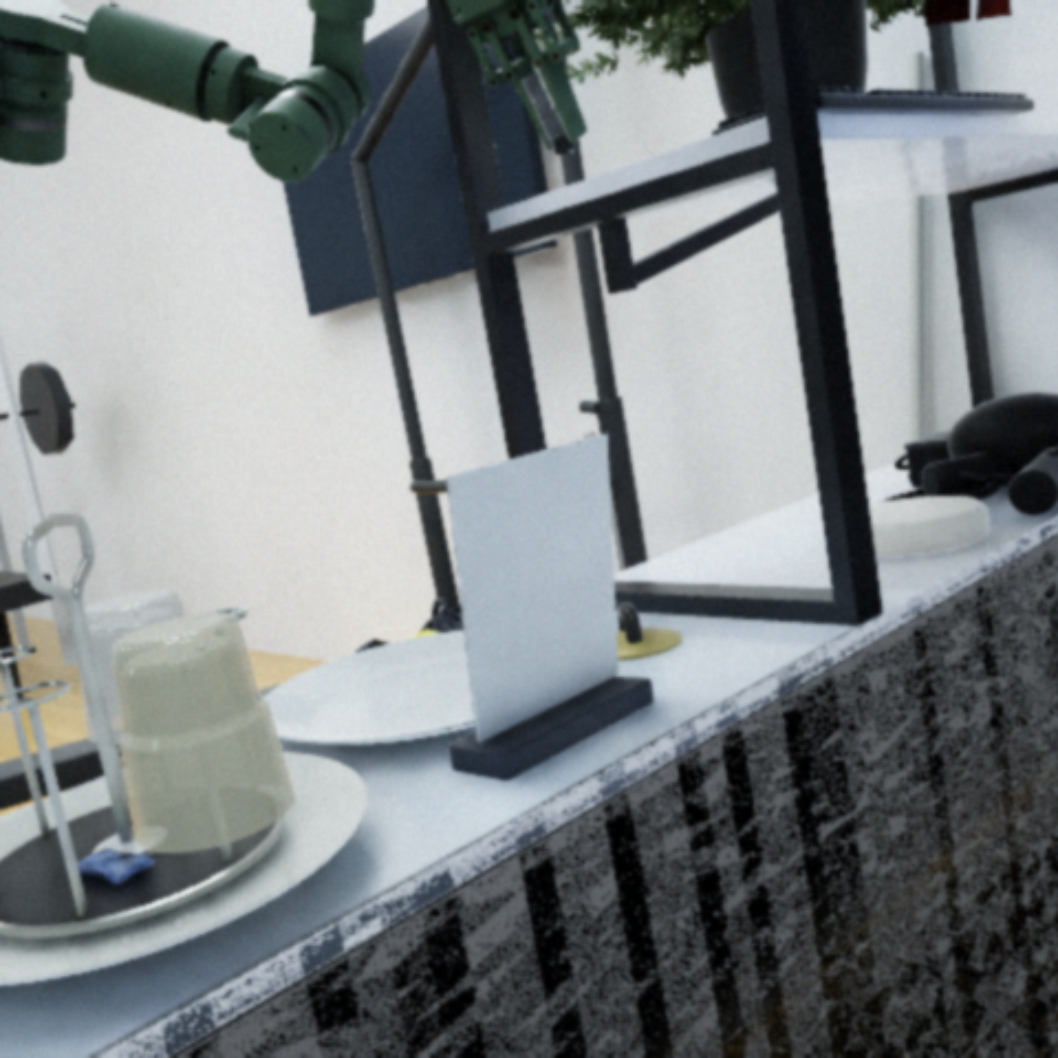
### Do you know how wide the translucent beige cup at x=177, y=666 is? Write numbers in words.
eight centimetres

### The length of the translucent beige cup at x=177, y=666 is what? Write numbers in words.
twelve centimetres

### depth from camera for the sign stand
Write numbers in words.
seventy-six centimetres

